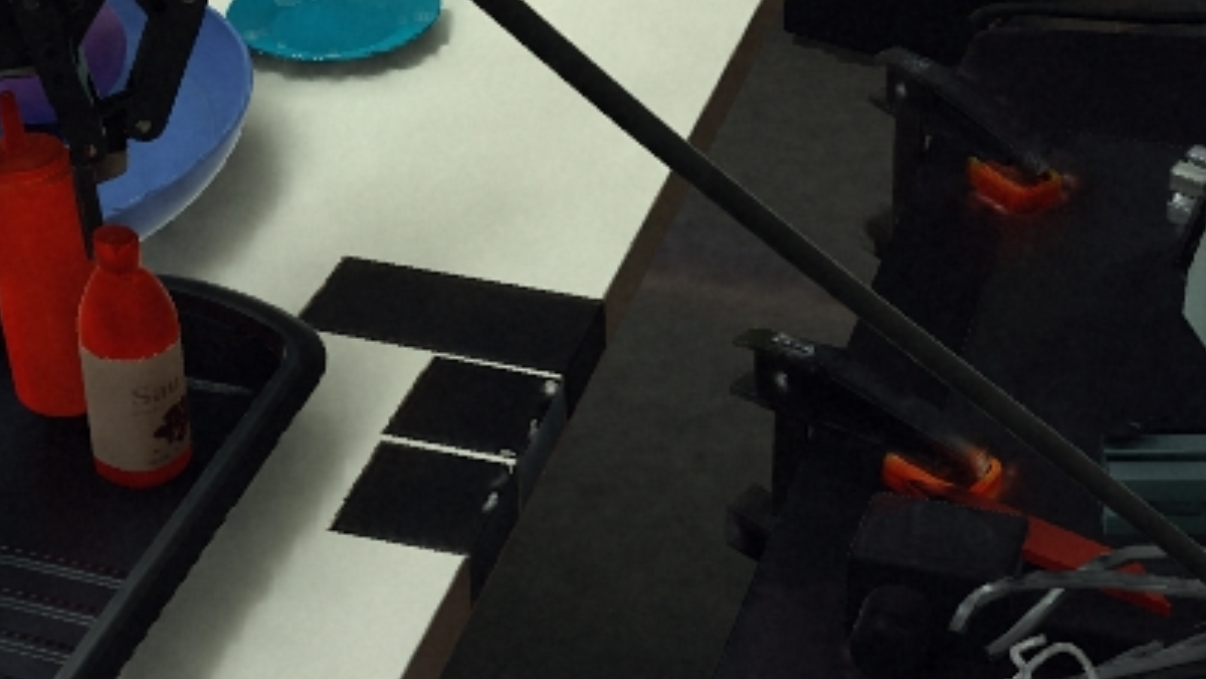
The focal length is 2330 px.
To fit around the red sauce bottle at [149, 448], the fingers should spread 3.2 cm.
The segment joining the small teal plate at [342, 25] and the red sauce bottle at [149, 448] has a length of 33.8 cm.
